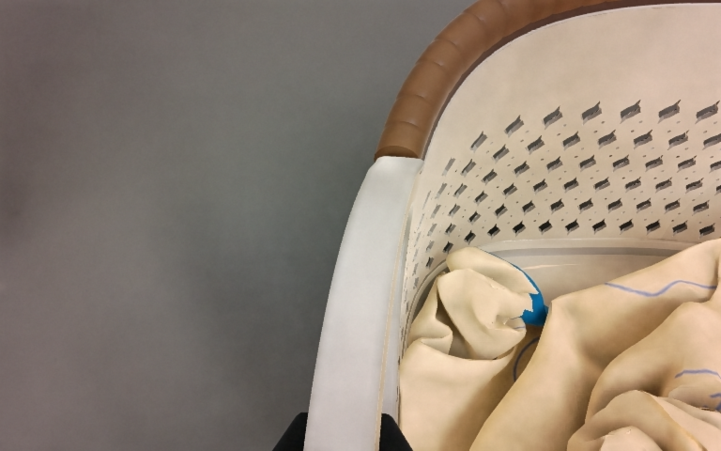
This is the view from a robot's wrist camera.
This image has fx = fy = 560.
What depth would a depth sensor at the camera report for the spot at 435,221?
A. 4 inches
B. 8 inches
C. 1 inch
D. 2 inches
B. 8 inches
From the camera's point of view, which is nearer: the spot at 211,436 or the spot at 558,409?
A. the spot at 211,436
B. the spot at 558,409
B. the spot at 558,409
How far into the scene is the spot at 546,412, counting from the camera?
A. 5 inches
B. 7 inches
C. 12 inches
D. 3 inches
B. 7 inches
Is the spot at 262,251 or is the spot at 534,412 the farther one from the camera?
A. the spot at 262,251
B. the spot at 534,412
A. the spot at 262,251
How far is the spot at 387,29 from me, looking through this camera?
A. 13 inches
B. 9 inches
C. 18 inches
A. 13 inches
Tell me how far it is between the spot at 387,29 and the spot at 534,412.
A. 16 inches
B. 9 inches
B. 9 inches
